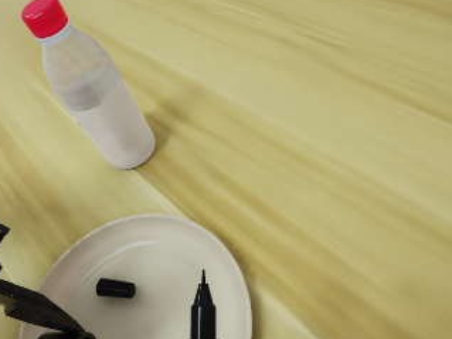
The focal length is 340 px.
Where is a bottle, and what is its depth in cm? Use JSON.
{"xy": [77, 78], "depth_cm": 27.9}
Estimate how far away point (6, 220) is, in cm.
38.5
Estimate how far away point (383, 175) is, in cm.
29.8
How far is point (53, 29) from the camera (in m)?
0.256
